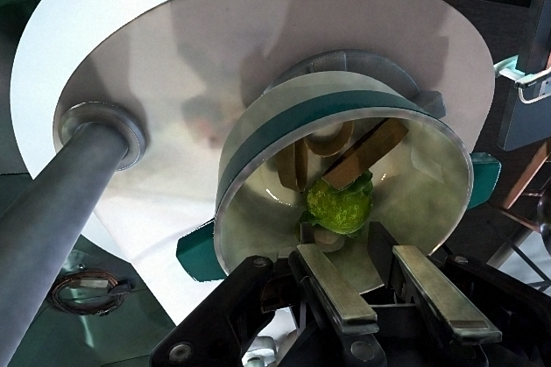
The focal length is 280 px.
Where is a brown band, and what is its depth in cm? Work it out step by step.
Position in the image: (346, 172)
Endpoints: (328, 183), (402, 122)
Size in pixels = sqrt((402 - 328)**2 + (183 - 122)**2) = 96 px
Physical size ~ 5.3 cm
Distance from the camera = focal length * physical size / size in pixels = 280 * 5.3 / 96 = 15.5 cm
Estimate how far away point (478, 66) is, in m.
0.190
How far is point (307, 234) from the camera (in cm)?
14.9
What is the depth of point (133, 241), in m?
0.222
